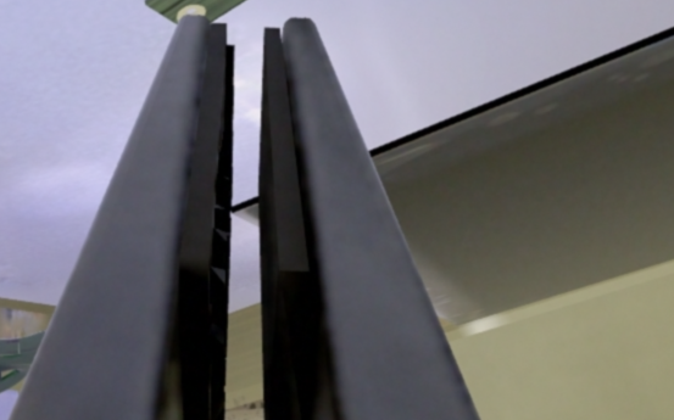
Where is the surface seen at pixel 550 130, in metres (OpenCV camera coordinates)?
(0.061, -0.023, 0.209)

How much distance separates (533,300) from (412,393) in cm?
53.1

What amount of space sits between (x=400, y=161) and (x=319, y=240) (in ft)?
0.50

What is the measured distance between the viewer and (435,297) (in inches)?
16.60

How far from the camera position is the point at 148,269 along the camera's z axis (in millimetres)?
43

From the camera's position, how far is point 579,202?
300mm

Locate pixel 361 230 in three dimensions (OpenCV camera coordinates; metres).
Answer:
(0.002, 0.001, 0.048)

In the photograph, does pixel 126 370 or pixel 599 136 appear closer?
pixel 126 370

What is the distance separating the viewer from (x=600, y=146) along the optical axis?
0.776ft

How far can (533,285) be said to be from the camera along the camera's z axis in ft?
1.57

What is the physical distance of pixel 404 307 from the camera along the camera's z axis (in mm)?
42

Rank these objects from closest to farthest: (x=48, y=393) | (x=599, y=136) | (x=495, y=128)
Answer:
(x=48, y=393) < (x=495, y=128) < (x=599, y=136)

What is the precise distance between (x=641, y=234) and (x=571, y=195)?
14.5 centimetres

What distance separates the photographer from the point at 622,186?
295 mm

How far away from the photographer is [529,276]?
44.1 centimetres

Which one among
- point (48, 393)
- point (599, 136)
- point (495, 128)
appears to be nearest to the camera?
point (48, 393)

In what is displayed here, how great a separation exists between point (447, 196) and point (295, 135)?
7.18 inches

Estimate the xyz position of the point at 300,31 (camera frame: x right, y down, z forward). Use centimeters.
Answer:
(-0.4, -2.1, 8.1)

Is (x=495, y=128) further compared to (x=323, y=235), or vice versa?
(x=495, y=128)

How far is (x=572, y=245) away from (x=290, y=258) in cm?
35.9

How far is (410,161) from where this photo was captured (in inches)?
7.86
